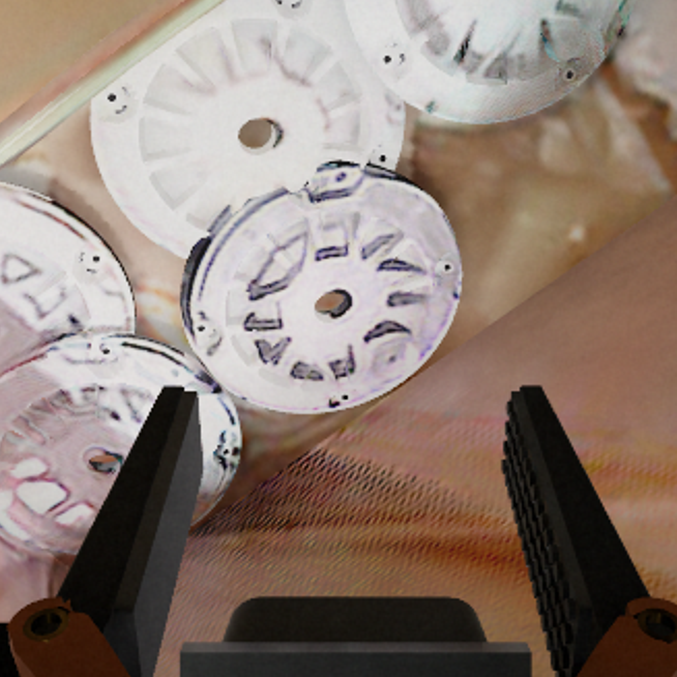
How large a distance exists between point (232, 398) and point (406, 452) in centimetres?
9.8

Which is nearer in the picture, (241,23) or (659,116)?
(241,23)

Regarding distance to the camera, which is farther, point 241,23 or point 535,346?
point 535,346

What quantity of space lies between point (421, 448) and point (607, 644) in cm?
32.6

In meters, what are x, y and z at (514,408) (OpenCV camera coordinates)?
(0.036, 0.014, 0.189)

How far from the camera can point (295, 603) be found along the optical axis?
0.088 metres

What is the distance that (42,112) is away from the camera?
0.189m

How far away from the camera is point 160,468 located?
16.8cm

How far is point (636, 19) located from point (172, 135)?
22.1 centimetres

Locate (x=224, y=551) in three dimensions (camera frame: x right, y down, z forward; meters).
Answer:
(-0.059, 0.111, 0.490)

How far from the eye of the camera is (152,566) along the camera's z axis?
15.0cm

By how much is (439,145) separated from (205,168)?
0.114m

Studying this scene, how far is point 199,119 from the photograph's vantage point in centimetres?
39.0

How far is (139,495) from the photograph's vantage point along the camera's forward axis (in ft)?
0.525

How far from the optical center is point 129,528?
15.2cm

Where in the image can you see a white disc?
(272, 276)

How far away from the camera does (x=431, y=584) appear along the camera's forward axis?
381 mm

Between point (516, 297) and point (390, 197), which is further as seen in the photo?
point (516, 297)
